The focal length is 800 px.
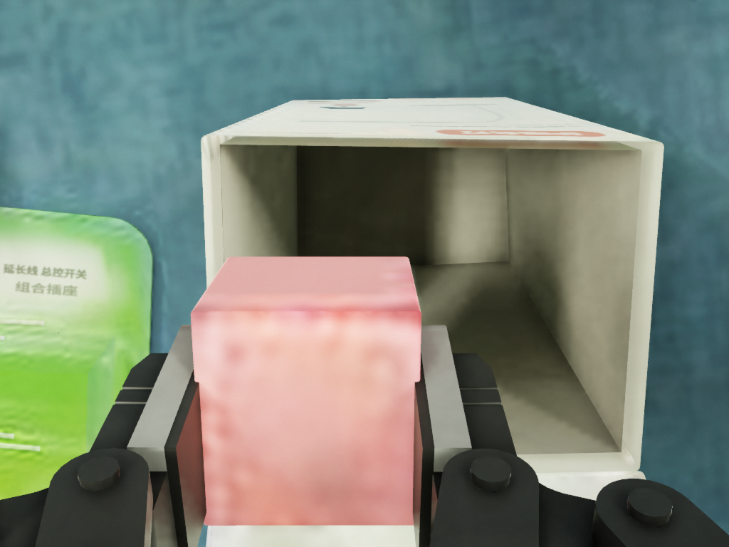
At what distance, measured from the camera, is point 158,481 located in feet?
0.351

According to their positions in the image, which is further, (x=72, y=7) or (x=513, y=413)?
(x=72, y=7)

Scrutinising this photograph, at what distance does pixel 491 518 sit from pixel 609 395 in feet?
0.408

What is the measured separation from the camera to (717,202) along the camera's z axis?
384 millimetres

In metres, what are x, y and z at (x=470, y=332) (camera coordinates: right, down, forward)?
(0.038, 0.021, 0.290)

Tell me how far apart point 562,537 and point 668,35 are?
322 mm

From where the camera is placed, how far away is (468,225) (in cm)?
38.0

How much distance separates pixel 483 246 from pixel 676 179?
97mm

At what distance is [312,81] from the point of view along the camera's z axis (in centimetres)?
37.0

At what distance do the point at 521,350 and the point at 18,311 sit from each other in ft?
0.844

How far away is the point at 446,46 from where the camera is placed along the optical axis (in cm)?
36.6

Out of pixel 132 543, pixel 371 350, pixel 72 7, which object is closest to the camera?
pixel 132 543

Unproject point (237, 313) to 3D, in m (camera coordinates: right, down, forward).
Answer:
(-0.019, 0.006, 0.119)

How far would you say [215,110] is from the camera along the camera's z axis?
37.3 cm

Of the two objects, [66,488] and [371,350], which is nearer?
[66,488]

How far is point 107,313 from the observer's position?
1.298ft

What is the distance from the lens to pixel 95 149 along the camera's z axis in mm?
377
